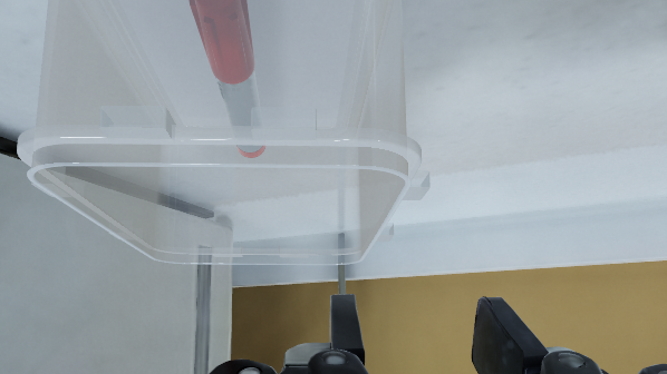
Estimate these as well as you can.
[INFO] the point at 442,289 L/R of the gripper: right
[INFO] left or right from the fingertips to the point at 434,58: right
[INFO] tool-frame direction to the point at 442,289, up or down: down
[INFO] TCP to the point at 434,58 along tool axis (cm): 11.5
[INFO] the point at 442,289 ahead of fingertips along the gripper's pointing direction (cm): 37.5
